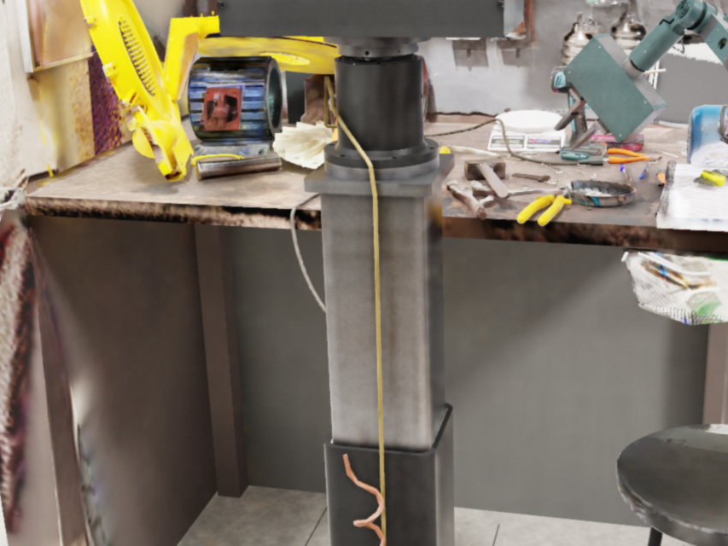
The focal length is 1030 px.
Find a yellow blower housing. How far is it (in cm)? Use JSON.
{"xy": [105, 3], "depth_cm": 170.9}
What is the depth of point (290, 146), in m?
1.92
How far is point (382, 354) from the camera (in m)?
1.21
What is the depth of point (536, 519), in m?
2.50
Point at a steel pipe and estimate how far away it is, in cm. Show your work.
Pixel: (260, 165)
Edges: (195, 171), (281, 164)
Size in pixels = √((281 - 195)² + (171 - 164)²) = 86 px
True size ≈ 15.7 cm
Distance = focal length × true size / size in pixels = 1030 × 15.7 / 86 = 188.0 cm
